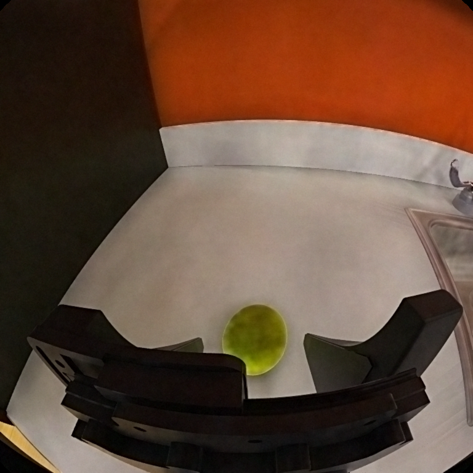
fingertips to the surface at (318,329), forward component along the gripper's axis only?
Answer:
approximately 4.3 centimetres
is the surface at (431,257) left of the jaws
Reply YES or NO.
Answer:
NO
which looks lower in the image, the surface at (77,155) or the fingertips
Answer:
the fingertips
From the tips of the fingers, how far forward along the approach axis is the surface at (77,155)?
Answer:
approximately 17.5 centimetres
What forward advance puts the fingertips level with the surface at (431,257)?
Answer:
approximately 11.0 centimetres
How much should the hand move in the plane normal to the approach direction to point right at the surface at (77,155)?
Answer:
left: 25.7 centimetres and up: 13.3 centimetres
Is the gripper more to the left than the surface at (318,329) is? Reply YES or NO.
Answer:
YES
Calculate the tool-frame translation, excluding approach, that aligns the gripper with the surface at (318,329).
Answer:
right: 6.9 centimetres and down: 3.8 centimetres
